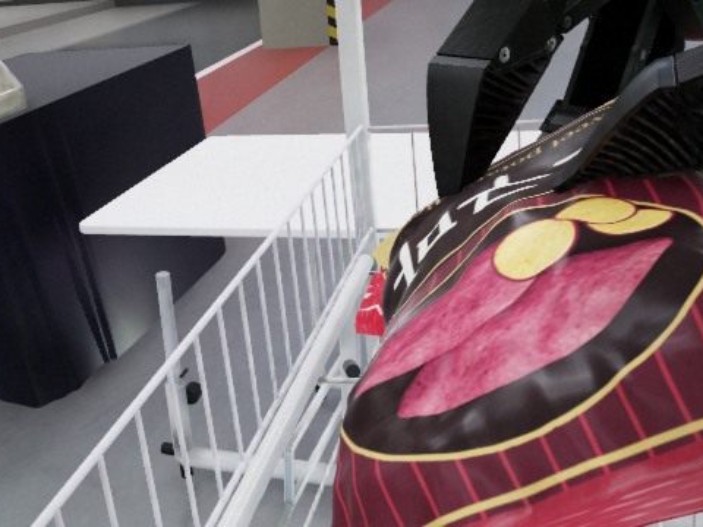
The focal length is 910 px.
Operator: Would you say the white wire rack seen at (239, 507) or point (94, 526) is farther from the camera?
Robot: point (94, 526)
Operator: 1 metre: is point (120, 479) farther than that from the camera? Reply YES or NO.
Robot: YES
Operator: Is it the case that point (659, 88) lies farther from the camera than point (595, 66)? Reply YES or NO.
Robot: NO
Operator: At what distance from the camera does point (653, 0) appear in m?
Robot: 0.37
